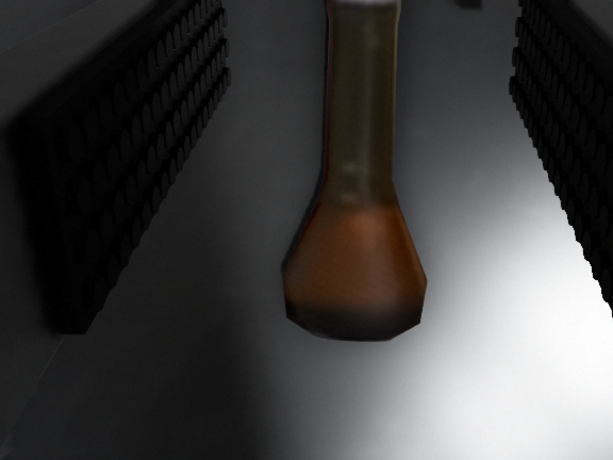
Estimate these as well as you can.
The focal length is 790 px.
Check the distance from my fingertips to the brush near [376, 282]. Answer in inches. about 2.3 in
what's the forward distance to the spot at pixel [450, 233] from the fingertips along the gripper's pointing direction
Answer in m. about 0.023 m
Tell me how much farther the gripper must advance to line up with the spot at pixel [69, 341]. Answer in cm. about 1.9 cm
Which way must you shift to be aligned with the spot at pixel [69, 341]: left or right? left
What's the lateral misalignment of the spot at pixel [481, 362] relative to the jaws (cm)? 2.5 cm right
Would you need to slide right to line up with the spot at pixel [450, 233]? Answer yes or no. yes
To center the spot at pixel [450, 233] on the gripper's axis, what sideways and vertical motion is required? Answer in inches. 0.7 in right, 2.0 in down
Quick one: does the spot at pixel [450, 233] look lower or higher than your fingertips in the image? lower
